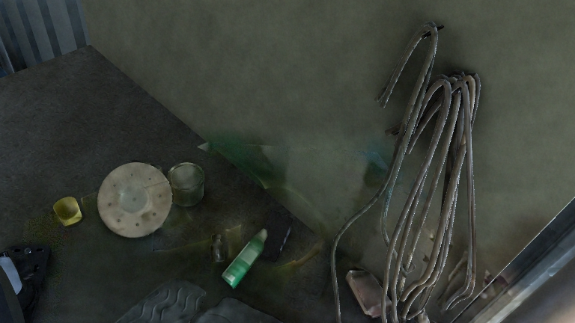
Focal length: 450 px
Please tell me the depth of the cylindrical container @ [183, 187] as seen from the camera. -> 33.6 in.
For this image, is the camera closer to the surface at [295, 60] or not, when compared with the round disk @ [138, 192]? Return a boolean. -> True
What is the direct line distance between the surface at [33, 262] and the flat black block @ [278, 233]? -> 16.5 in.
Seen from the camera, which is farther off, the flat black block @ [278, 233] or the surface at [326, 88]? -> The flat black block @ [278, 233].
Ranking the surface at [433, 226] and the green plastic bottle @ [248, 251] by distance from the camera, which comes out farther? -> The green plastic bottle @ [248, 251].
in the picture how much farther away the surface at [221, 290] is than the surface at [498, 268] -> 6.9 in.
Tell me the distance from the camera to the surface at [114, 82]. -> 43.5 in.
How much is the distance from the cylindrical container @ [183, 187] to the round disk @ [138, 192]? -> 3.2 in.
